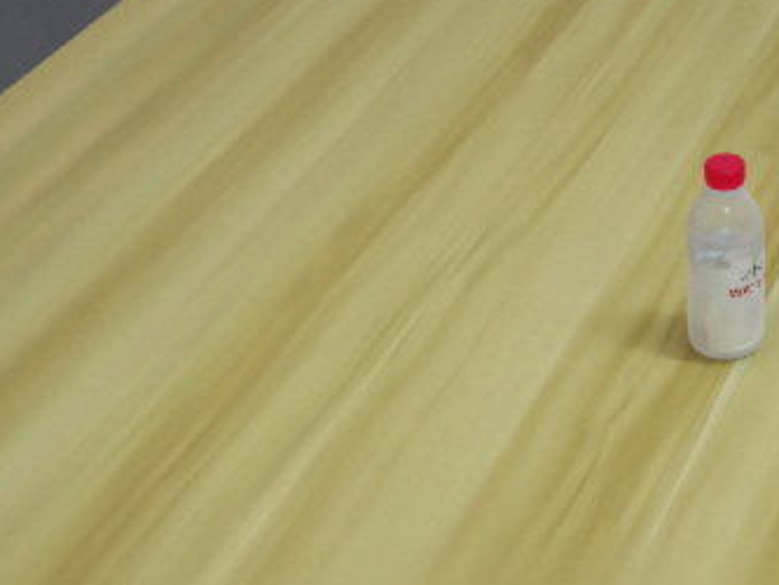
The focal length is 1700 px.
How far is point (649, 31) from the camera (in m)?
1.83
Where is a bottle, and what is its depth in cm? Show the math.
Pixel: (738, 260)
Endpoints: (687, 269), (764, 269)
Size in the image = 764 - 687 = 77 px
Real size ≈ 5.9 cm
Depth = focal length · real size / size in the image = 1700 · 5.9 / 77 = 130.3 cm
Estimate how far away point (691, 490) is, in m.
1.25
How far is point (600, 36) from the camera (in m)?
1.84
